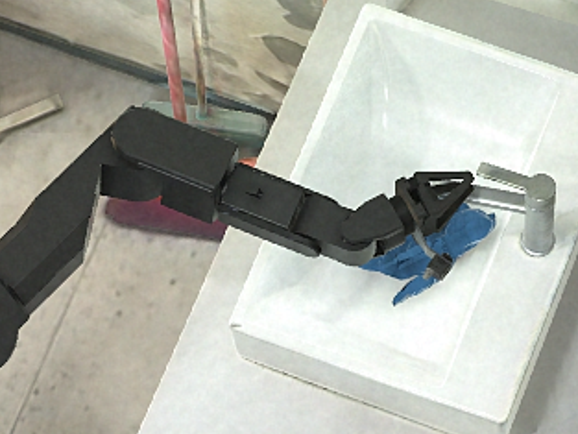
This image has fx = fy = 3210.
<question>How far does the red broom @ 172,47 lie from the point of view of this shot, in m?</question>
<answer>5.08 meters</answer>
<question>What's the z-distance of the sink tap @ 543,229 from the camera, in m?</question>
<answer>4.43 meters</answer>
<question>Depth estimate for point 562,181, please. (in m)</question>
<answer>4.56 meters</answer>
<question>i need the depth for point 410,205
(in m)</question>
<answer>4.31 meters</answer>
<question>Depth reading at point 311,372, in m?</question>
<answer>4.55 meters</answer>
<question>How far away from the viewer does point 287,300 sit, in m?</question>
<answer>4.60 meters</answer>
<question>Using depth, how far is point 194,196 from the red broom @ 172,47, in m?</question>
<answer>0.78 meters</answer>
